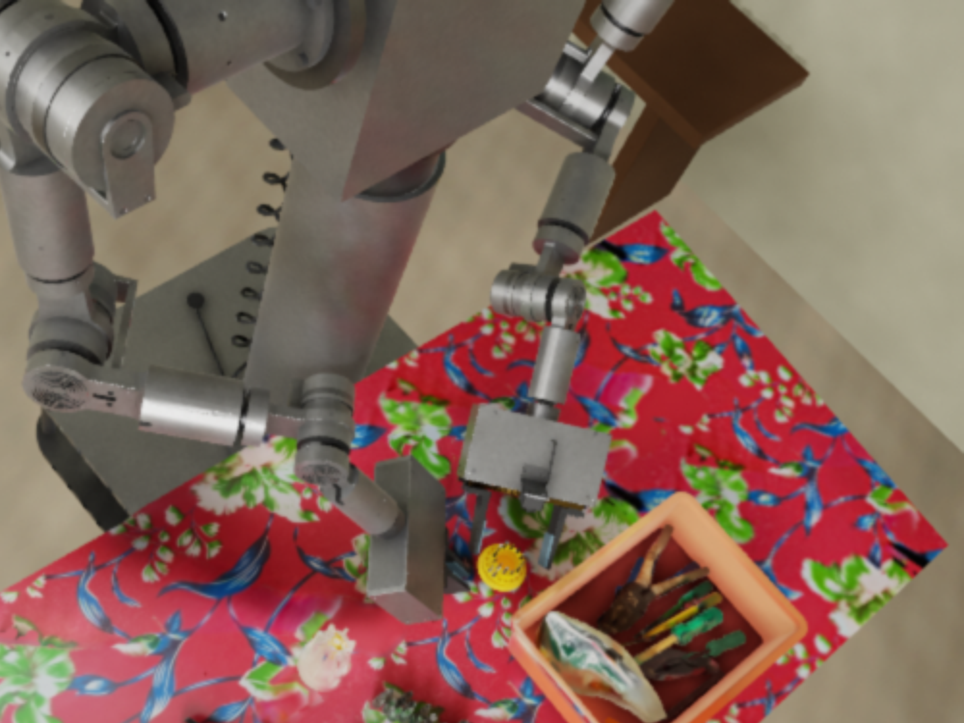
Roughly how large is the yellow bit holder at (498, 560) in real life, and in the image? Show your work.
True size: about 5.4 cm
Edge pixels: (502, 543), (502, 591)
Size in pixels = 591 - 543 = 48 px
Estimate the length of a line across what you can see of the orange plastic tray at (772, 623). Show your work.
True size: about 20.6 cm
Edge pixels: (588, 558), (719, 709)
Size in pixels = sqrt((719 - 588)^2 + (709 - 558)^2) = 200 px
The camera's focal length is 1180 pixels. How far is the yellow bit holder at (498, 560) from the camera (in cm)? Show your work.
Depth = focal length * true size / size in pixels = 1180 * 5.4 / 48 = 132.8 cm
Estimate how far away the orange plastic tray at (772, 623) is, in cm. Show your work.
Depth = focal length * true size / size in pixels = 1180 * 20.6 / 200 = 121.5 cm
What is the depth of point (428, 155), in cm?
114.4
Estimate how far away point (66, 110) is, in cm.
76.6
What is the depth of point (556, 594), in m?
1.27
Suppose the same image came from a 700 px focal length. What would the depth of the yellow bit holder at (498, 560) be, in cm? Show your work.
Depth = focal length * true size / size in pixels = 700 * 5.4 / 48 = 78.8 cm
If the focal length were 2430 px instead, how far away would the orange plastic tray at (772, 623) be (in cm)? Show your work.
Depth = focal length * true size / size in pixels = 2430 * 20.6 / 200 = 250.3 cm
